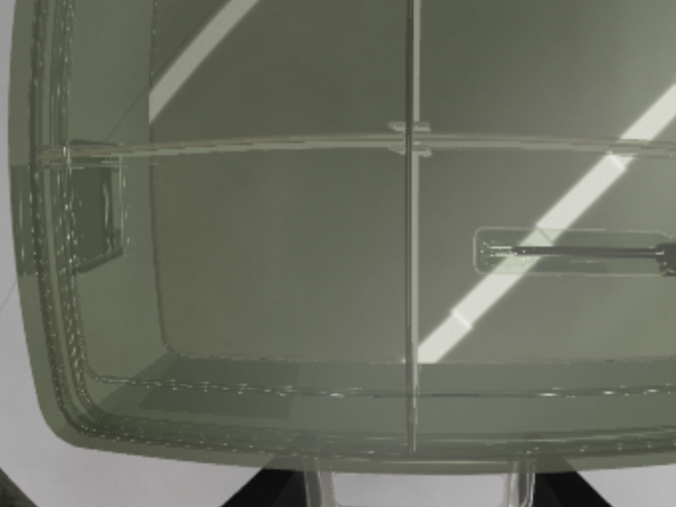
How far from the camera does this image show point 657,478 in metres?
0.155

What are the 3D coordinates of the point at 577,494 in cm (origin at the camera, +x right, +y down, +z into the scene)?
(3.4, 3.6, 7.2)

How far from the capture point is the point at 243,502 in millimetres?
76

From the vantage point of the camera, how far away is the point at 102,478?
0.623 ft

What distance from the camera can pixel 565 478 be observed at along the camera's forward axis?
0.078 meters

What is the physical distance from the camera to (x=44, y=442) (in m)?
0.192

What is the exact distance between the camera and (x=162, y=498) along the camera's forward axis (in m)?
0.187

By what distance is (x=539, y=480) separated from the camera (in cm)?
8.3

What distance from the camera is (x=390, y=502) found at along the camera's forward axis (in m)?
0.171

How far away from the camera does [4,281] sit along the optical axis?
18.2 cm

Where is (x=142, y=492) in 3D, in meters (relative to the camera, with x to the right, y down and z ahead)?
(-0.075, 0.085, 0.188)

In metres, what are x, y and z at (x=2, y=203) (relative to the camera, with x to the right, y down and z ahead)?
(-0.120, -0.018, 0.177)
